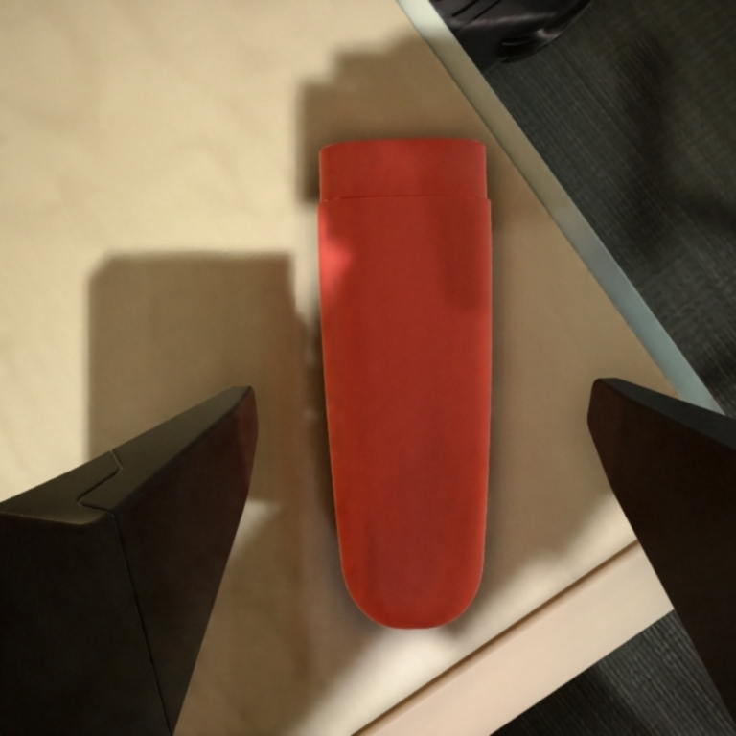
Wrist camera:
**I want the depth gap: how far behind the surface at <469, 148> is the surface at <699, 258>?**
69.8cm

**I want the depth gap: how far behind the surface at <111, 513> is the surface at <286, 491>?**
9.1cm

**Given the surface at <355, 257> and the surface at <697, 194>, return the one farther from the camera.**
The surface at <697, 194>

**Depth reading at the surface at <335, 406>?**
13.3cm

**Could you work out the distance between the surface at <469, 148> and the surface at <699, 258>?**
84.3cm

